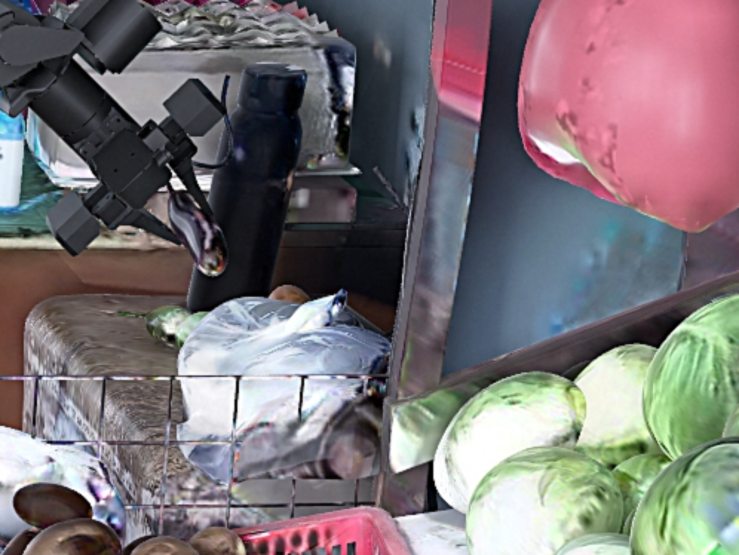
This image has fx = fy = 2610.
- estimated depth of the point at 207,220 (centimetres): 231
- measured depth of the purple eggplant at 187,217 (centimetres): 233
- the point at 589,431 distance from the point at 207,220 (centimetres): 44
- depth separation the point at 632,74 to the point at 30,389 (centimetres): 69
